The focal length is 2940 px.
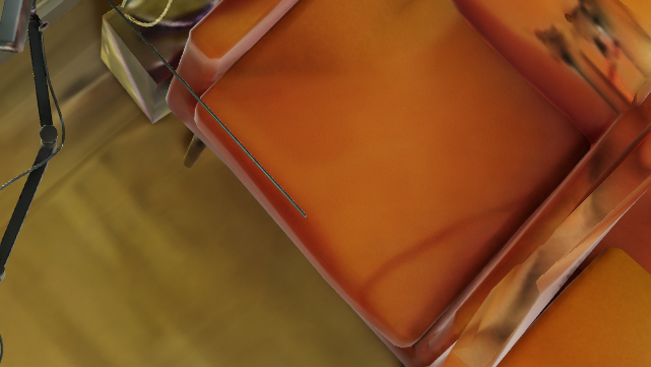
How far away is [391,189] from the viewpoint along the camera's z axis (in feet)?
16.73

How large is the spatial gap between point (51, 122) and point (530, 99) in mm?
1008

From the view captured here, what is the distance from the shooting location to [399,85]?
5128mm

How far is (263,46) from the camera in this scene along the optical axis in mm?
5142

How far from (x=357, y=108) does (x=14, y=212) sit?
855mm

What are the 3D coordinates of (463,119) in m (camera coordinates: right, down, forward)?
(0.240, -0.111, 5.116)

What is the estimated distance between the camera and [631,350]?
16.588 feet

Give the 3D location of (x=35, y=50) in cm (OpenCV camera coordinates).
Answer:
(-44.8, -20.5, 452.6)

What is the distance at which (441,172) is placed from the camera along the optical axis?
5101 millimetres

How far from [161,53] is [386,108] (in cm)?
44.6

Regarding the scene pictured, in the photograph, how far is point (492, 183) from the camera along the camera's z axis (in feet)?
16.72

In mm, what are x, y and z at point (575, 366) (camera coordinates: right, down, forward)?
(428, 313, 5048)

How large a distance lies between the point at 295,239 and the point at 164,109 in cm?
52.0

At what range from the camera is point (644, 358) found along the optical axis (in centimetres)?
505.3

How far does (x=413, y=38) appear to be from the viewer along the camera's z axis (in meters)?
5.14

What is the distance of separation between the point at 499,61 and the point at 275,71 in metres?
0.39

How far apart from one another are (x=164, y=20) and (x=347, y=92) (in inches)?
15.59

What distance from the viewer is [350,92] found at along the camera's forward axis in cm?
512.9
